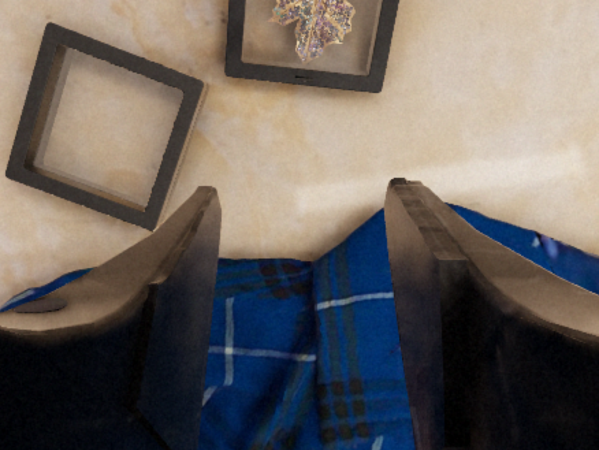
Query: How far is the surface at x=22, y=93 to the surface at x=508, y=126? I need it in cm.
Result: roughly 22.6 centimetres
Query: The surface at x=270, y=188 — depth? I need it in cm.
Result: roughly 27.7 centimetres
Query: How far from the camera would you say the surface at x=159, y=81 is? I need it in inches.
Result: roughly 9.7 inches
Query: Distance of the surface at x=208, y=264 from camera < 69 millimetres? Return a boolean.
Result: false
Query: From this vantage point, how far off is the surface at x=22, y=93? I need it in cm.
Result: roughly 26.6 centimetres
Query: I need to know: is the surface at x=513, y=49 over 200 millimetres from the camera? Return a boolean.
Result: true
